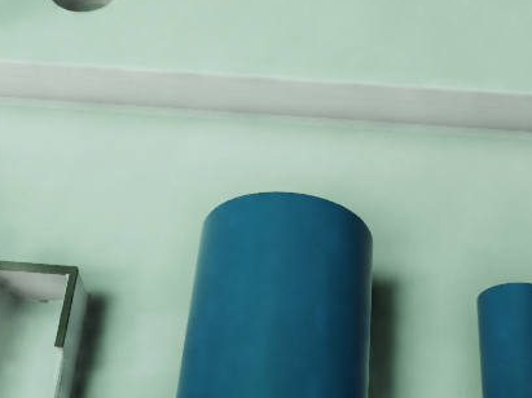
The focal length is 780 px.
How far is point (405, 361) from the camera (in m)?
0.155
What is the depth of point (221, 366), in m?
0.122
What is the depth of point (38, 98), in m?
0.184
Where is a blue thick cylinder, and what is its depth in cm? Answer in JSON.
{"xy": [308, 279], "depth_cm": 12.7}
